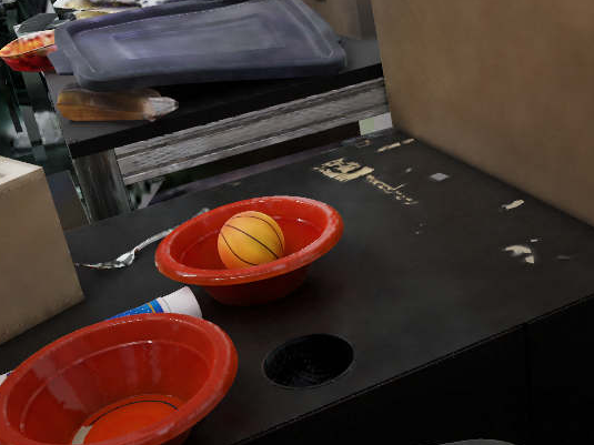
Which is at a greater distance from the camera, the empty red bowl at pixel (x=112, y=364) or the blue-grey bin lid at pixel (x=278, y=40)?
The blue-grey bin lid is the farther one.

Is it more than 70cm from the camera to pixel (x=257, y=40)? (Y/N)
Y

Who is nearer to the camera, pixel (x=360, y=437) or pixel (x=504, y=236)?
Pixel (x=360, y=437) is closer to the camera.

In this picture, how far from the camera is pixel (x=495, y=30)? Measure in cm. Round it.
It's roughly 83cm from the lens.

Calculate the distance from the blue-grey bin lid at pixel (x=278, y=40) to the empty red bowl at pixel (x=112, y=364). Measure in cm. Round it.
Best guess: 63cm.

